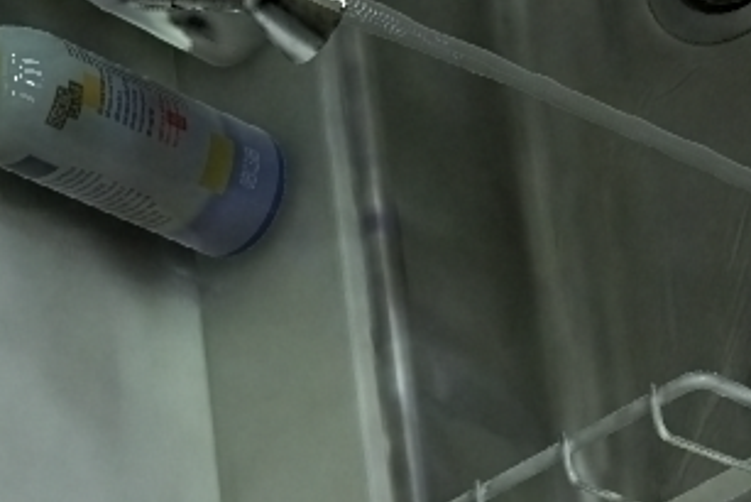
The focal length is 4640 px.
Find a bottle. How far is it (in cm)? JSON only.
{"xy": [37, 108], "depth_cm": 207.0}
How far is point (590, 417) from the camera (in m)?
2.168
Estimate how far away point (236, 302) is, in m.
2.174
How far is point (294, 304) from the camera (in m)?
2.143
